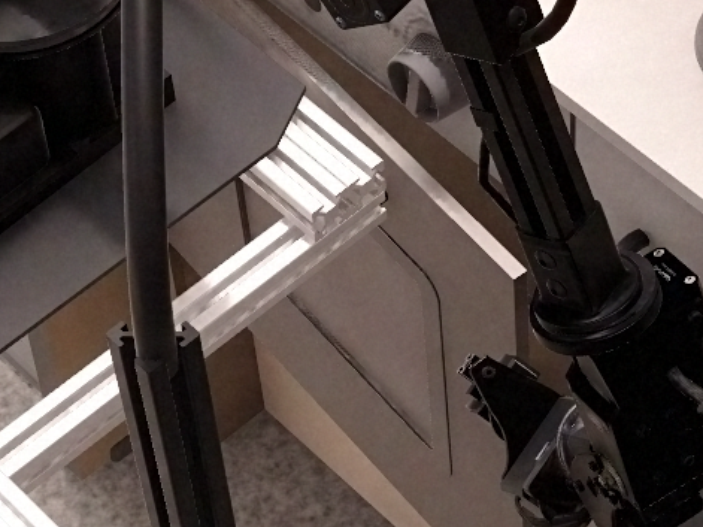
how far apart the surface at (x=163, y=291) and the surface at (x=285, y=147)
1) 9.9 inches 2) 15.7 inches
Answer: 2
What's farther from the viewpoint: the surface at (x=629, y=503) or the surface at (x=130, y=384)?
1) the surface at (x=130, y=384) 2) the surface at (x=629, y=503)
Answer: 2
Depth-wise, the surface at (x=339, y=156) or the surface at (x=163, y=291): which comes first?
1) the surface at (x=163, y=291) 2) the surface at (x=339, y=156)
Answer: 1
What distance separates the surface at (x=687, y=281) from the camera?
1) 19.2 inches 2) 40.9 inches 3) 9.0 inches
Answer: 2
